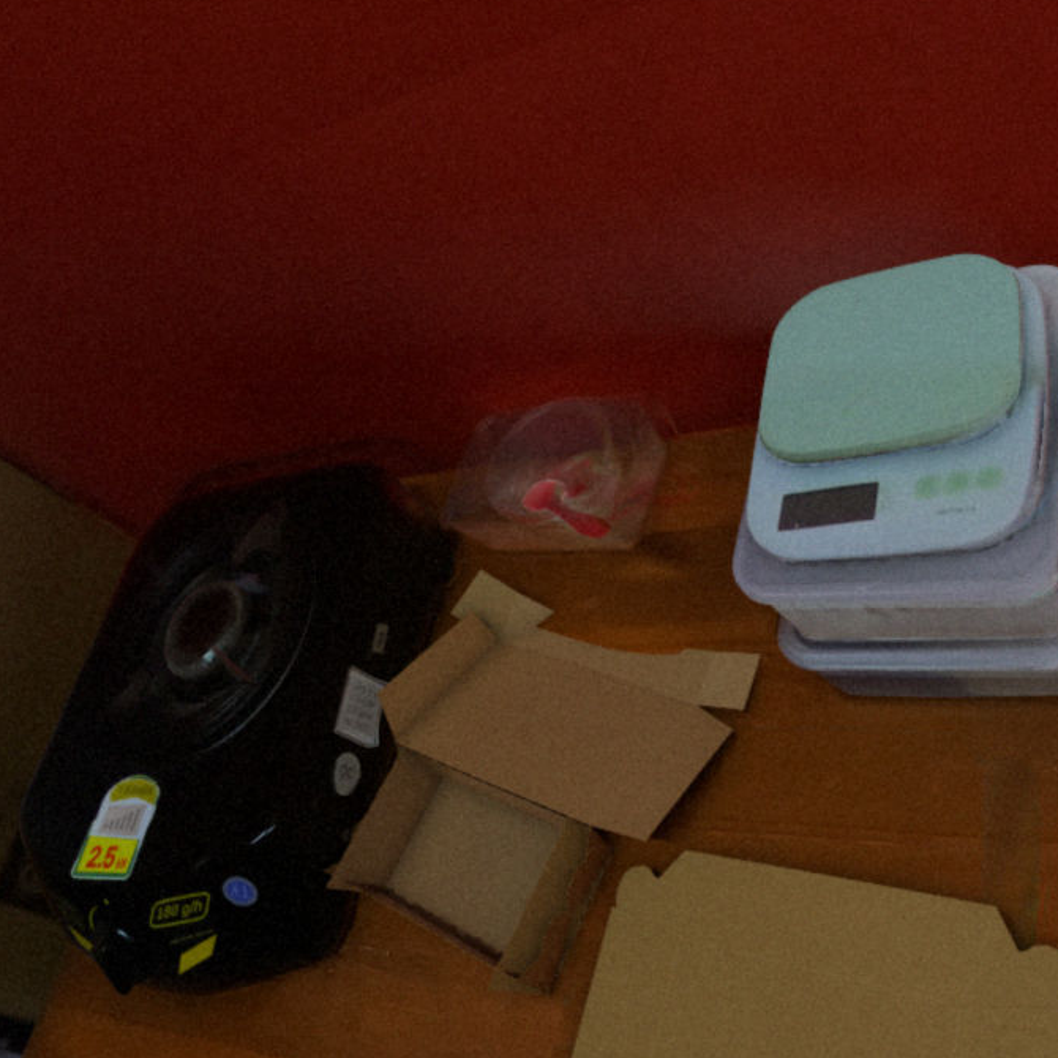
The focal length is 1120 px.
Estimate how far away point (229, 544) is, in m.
0.954
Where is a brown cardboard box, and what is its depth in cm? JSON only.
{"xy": [589, 700], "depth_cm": 77.5}
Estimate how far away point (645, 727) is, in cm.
73.6
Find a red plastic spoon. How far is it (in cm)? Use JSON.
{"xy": [547, 499], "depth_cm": 82.3}
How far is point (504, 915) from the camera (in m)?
0.733
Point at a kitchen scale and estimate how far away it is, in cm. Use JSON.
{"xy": [896, 439], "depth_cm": 56.8}
